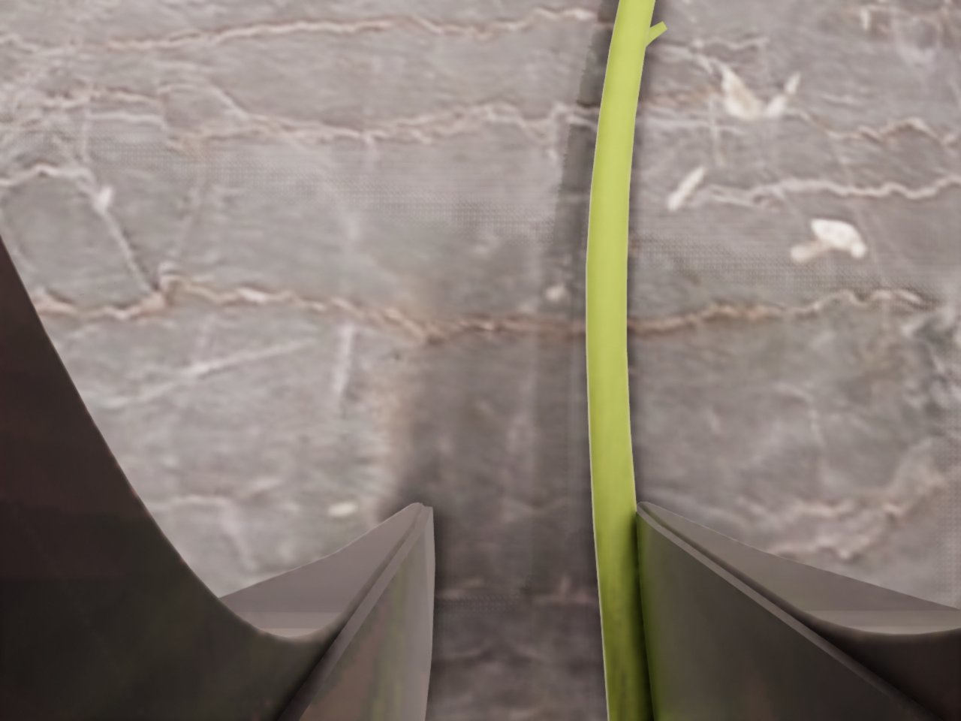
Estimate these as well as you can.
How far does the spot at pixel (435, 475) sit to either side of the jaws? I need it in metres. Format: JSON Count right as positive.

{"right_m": -0.012}

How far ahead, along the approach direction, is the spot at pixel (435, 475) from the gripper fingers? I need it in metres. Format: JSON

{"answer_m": 0.011}

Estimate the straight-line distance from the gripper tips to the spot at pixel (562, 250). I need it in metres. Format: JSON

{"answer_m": 0.042}

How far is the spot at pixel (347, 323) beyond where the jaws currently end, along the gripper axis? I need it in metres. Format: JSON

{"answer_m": 0.027}

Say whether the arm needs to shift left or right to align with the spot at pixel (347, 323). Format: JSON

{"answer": "left"}

